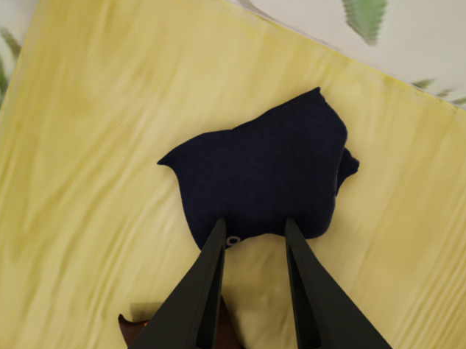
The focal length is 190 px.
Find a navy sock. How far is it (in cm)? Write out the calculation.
Position in the image: (243, 163)
Edge pixels: (184, 215), (348, 149)
Size in the image = sqrt((348 - 184)^2 + (215 - 149)^2) = 177 px
Real size: about 11.8 cm
Depth = focal length * real size / size in the image = 190 * 11.8 / 177 = 12.7 cm
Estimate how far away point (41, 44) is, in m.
0.141
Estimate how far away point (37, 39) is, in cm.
14.1
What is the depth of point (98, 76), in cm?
14.1
